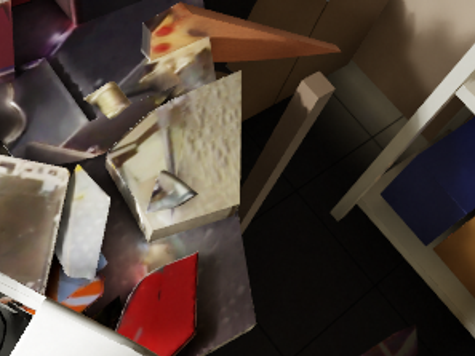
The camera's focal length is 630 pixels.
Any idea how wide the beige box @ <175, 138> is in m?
roughly 0.156 m
